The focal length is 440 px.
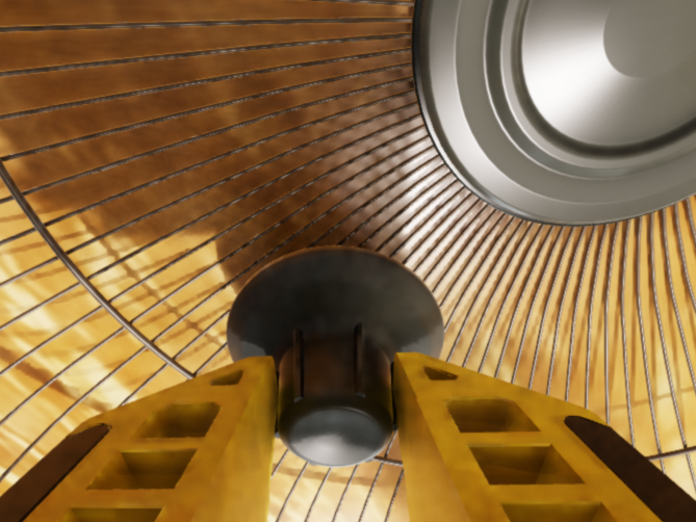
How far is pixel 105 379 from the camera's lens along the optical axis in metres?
0.127

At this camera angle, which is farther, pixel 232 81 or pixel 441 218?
pixel 441 218

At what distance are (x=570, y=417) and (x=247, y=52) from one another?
0.100 metres

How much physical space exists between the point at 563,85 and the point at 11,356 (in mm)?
192

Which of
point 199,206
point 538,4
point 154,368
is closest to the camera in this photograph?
point 538,4

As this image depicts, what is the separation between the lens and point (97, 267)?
13.4 cm

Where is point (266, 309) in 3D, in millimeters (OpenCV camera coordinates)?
(-20, 12, 103)

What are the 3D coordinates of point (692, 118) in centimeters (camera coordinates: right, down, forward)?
(8.5, -3.5, 11.6)

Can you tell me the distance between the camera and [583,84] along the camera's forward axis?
4.27 inches

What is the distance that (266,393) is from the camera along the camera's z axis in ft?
0.285

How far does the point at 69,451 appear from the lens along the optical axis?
0.193ft

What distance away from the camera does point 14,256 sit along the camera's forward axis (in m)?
0.130

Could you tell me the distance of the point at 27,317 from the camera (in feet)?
0.465

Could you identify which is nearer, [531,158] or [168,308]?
[531,158]

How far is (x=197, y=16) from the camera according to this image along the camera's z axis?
3.97 inches

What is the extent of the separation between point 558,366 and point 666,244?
0.055 metres

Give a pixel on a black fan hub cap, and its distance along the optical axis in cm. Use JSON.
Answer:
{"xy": [345, 392], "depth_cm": 8.7}

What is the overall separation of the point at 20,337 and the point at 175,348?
0.053 meters
